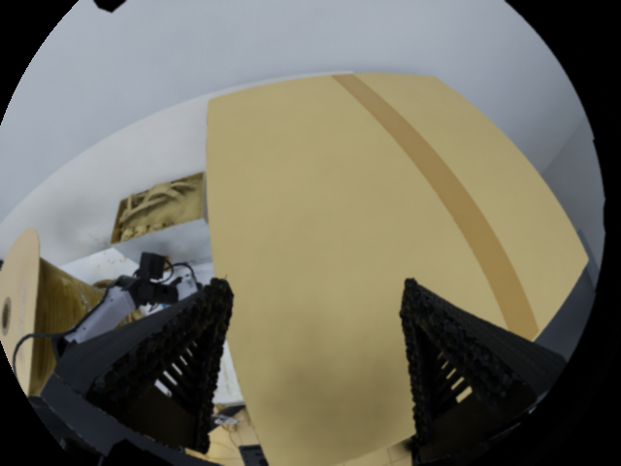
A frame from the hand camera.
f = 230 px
Q1. What's the left-right, up-down, front-back correction to get the jaws on point <345, 294>? No need to be exact.
A1. right 2 centimetres / down 5 centimetres / forward 5 centimetres

Q2. Say whether point <243, 205> is less than 10 centimetres from the pincer tips. Answer yes or no.
A2. no

Q3. Is point <331, 177> less than 20 centimetres from where the fingers end? Answer yes or no.
A3. yes

